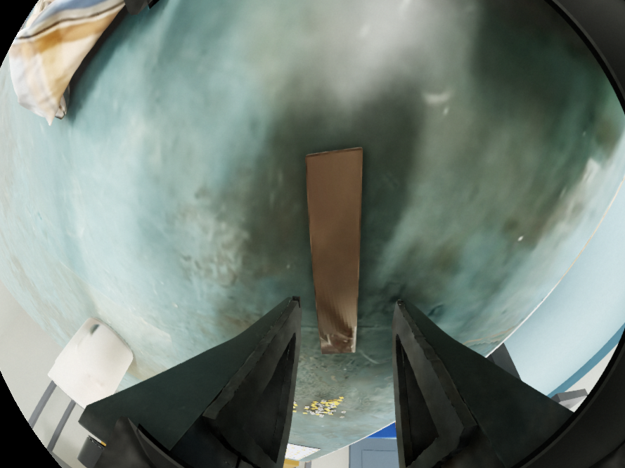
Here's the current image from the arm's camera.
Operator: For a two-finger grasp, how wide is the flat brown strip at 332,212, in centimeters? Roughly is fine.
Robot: 2
